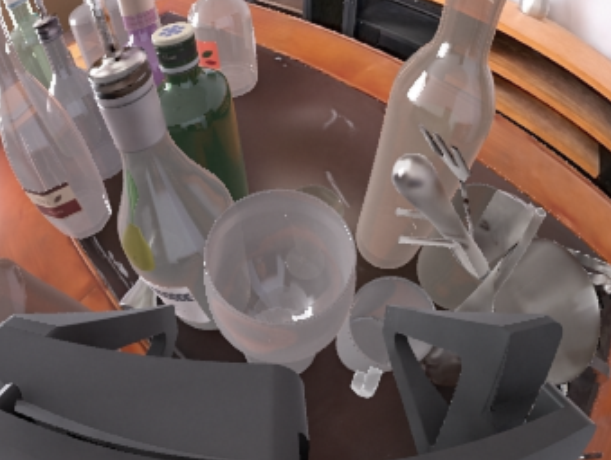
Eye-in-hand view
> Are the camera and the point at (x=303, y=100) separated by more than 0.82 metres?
No
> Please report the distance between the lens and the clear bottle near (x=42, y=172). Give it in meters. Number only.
0.235
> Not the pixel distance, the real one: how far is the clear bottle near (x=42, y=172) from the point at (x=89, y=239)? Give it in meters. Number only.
0.125
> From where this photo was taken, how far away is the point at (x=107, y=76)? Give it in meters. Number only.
0.104
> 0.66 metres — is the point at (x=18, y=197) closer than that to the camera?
Yes
